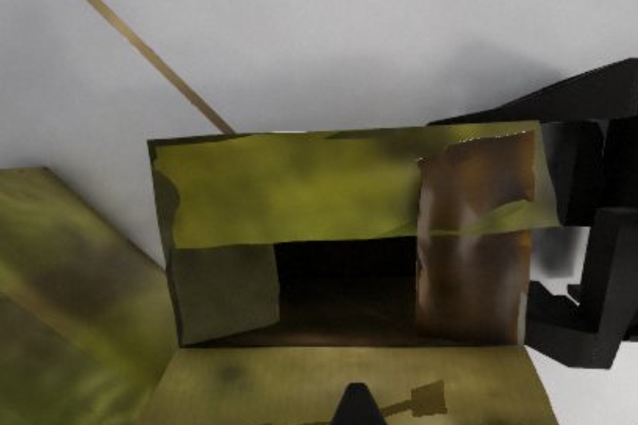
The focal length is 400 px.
To reach pixel [211, 347], the hand has to go left.
In the gripper's forward direction, the gap from the tips to the olive-green cardboard box @ [365, 228] measures 53 millimeters.
According to the wrist camera, the olive-green cardboard box @ [365, 228] sits relative to the claw's center line at 29 millimeters up.
